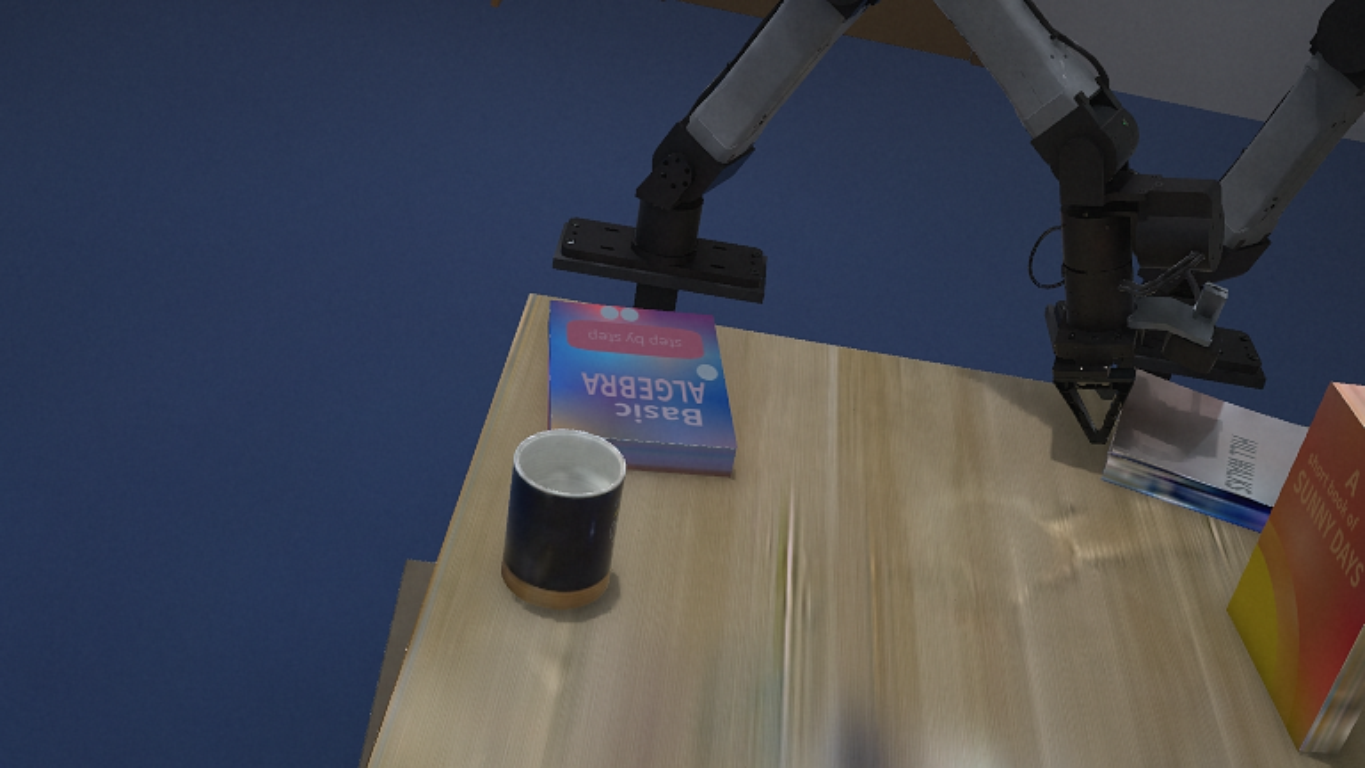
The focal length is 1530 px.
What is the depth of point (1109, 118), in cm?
123.8
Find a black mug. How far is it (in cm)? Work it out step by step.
Location: (582, 530)
Opposite edges: (553, 609), (573, 430)
Span in pixels = √((573 − 553)² + (609 − 430)²) = 180 px
Actual span ≈ 12.8 cm
Depth = focal length × actual span / span in pixels = 1530 × 12.8 / 180 = 108.8 cm
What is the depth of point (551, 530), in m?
1.05
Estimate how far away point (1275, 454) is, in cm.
134.9
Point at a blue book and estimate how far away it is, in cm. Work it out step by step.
Location: (626, 372)
Opposite edges: (547, 382), (728, 395)
Span in pixels = √((728 − 547)² + (395 − 382)²) = 181 px
Actual span ≈ 15.3 cm
Depth = focal length × actual span / span in pixels = 1530 × 15.3 / 181 = 129.3 cm
